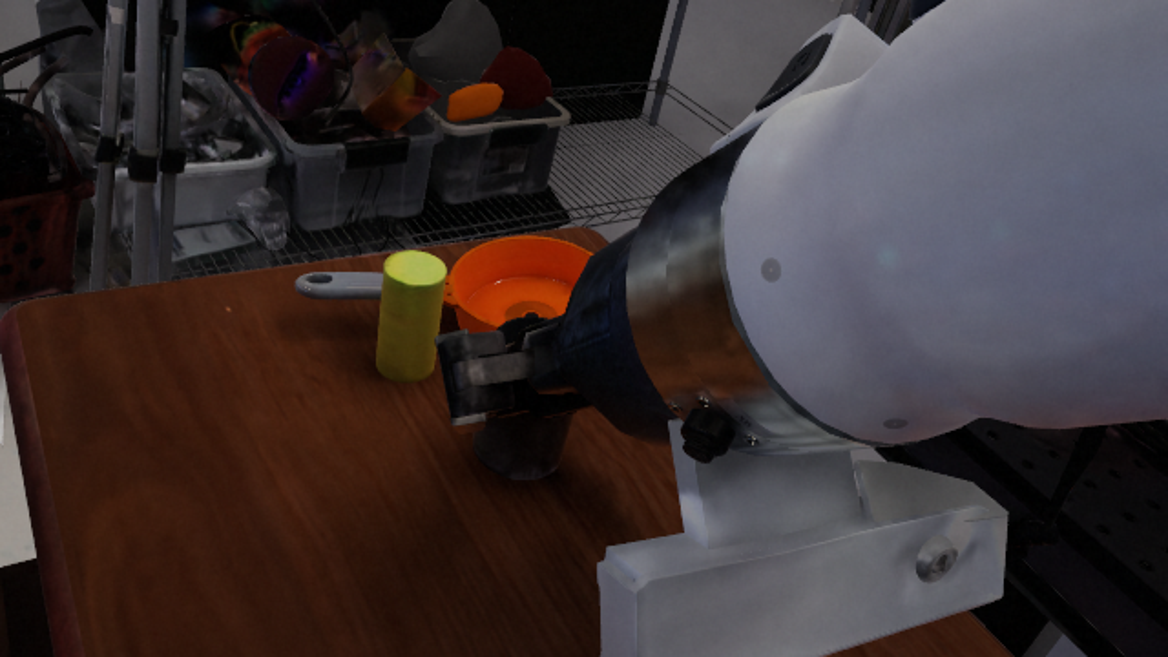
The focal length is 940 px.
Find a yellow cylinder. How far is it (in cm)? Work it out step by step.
Position in the image: (418, 291)
Edge pixels: (404, 383), (416, 251)
Apparent size = √((416 - 404)² + (383 - 251)²) = 133 px
Real size ≈ 6.6 cm
Distance = focal length × real size / apparent size = 940 × 6.6 / 133 = 46.6 cm
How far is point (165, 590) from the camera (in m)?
0.352
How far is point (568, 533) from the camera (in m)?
0.412
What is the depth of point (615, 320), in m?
0.268
